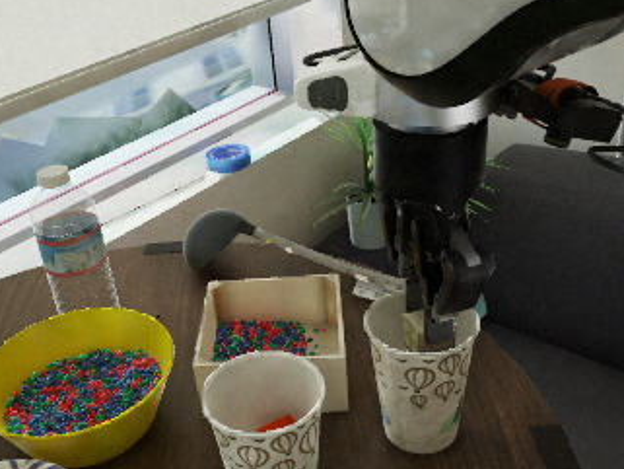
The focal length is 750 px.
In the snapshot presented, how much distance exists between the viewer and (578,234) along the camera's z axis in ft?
5.147

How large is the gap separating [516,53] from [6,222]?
4.229 feet

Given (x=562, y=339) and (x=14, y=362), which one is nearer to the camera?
(x=14, y=362)

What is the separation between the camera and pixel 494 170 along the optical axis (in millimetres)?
1720

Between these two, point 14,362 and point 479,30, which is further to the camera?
point 14,362

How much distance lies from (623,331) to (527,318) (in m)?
0.210

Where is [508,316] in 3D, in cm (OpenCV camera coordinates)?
(44.9, 18.9, 175.8)

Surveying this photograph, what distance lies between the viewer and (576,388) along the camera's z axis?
158.9 centimetres

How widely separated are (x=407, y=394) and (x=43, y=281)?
1.683 feet

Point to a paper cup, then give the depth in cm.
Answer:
(282, 384), 57.4 cm

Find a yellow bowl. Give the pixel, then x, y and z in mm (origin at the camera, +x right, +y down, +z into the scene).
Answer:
(67, 399), at (-225, 152, 674)

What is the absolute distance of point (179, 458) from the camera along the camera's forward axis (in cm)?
63.1

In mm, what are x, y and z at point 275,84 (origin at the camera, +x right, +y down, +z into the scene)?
(-96, -381, 1923)

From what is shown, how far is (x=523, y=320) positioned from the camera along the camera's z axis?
5.683 feet

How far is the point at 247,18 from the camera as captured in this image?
158.7 centimetres

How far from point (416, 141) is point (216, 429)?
23.6 centimetres

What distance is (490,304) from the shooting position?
5.833 feet

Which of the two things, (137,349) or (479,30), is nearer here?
(479,30)

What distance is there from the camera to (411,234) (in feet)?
1.806
